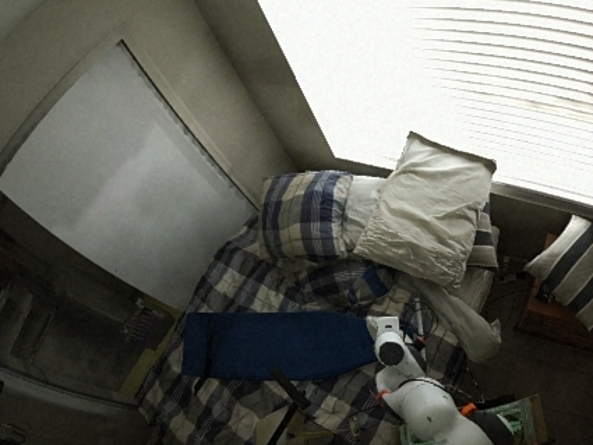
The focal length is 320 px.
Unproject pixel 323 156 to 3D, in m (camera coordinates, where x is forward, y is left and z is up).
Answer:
(2.075, -0.173, 0.436)

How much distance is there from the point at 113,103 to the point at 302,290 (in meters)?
1.361

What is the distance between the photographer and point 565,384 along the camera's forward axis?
124.5cm

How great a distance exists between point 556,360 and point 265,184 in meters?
2.083

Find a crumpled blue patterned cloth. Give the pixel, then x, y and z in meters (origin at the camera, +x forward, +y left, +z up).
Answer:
(369, 285), at (1.442, -0.332, -0.299)

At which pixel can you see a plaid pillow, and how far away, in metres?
(296,222), 1.500 metres

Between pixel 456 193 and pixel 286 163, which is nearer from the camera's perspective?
pixel 456 193

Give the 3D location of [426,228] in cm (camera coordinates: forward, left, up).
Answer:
(120.2, -51.9, -3.0)

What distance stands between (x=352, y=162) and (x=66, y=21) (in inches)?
70.93

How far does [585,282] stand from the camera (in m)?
0.891

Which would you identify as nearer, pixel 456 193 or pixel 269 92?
pixel 456 193

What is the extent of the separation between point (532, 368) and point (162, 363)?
2267 millimetres

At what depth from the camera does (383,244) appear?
1.206 m

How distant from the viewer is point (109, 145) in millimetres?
1413

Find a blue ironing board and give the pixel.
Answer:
[317,357]

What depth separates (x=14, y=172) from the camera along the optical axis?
105.0 cm

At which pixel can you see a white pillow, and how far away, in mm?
[438,189], 1265 mm

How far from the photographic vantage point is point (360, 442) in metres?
1.143

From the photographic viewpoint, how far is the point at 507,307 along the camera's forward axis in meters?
1.683

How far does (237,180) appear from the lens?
210.5 centimetres

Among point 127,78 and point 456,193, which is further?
point 127,78
